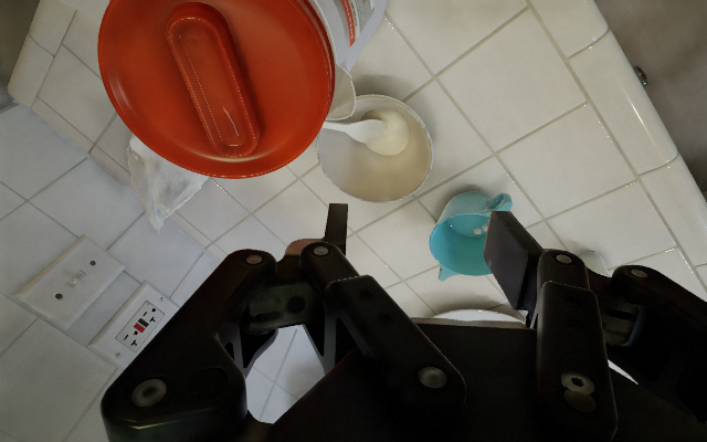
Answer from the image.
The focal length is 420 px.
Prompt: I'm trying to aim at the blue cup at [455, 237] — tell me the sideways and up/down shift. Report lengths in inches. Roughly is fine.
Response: right by 4, down by 7

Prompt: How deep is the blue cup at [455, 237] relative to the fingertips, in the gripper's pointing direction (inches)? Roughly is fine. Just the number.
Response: 13

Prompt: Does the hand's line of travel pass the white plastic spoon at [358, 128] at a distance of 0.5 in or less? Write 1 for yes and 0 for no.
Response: 0

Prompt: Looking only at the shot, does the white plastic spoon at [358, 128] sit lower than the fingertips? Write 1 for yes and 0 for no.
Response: 0

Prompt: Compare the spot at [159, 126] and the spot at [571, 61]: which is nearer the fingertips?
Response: spot at [159, 126]

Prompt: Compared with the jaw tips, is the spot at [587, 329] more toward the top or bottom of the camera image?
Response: bottom

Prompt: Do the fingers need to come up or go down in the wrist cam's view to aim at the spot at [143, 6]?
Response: up

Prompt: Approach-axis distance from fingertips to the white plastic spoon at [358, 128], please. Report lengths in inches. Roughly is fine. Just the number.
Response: 12

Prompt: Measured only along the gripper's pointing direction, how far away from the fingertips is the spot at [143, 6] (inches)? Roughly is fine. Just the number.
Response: 3

